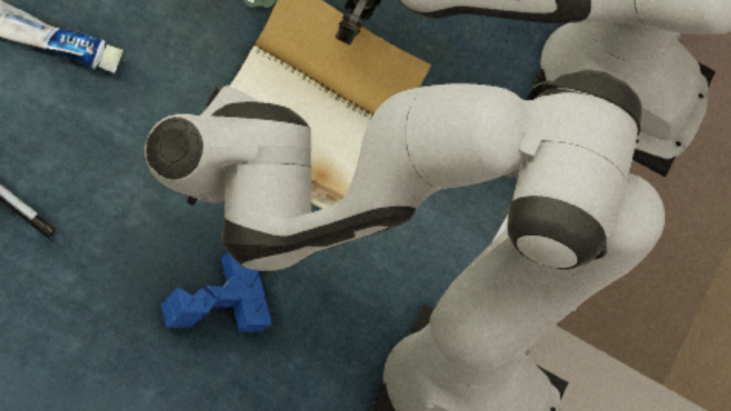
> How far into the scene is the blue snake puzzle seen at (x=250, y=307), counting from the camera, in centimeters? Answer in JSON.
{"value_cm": 436}
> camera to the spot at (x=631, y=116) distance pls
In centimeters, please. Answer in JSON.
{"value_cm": 381}
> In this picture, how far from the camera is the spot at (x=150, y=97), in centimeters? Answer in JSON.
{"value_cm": 447}
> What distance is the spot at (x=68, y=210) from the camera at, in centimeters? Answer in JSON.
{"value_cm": 438}
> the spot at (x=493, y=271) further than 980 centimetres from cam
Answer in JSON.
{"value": false}
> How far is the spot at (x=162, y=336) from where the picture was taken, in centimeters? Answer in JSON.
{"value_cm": 434}
